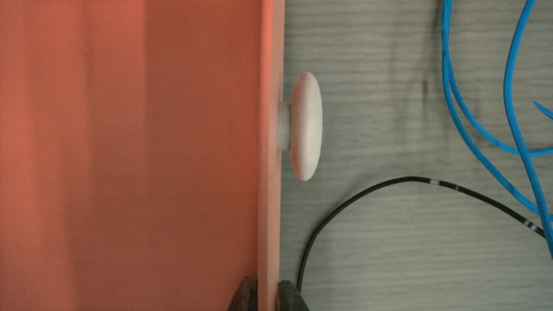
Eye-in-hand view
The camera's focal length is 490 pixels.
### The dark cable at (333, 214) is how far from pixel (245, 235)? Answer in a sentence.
Going straight from pixel (245, 235) to the dark cable at (333, 214) covers 34 millimeters.

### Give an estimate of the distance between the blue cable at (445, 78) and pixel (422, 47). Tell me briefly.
Straight-line distance, the blue cable at (445, 78) to pixel (422, 47): 18 millimeters.

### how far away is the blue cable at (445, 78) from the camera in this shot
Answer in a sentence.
The distance from the camera to the blue cable at (445, 78) is 150 millimeters.

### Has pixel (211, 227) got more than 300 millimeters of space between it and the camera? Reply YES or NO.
NO

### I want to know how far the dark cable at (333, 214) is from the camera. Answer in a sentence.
The picture puts the dark cable at (333, 214) at a depth of 163 millimeters.

